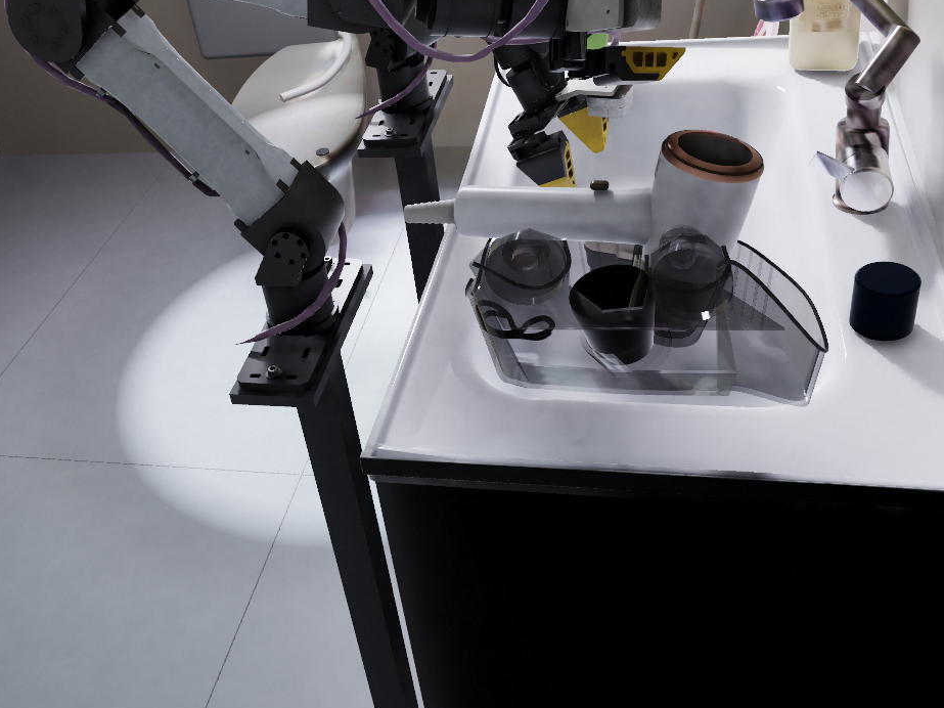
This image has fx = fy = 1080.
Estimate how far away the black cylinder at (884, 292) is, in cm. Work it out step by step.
True size ≈ 6.9 cm
Edge pixels: (877, 340), (890, 261)
Size in pixels = √((890 - 877)² + (340 - 261)²) = 80 px
Distance from the camera = focal length · true size / size in pixels = 1080 · 6.9 / 80 = 93.2 cm
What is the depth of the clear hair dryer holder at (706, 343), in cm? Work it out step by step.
True size ≈ 25.2 cm
Edge pixels: (466, 297), (821, 321)
Size in pixels = √((821 - 466)² + (321 - 297)²) = 356 px
Distance from the camera = focal length · true size / size in pixels = 1080 · 25.2 / 356 = 76.4 cm
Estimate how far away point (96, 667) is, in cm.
173.5
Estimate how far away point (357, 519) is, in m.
1.16
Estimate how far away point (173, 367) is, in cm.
236.3
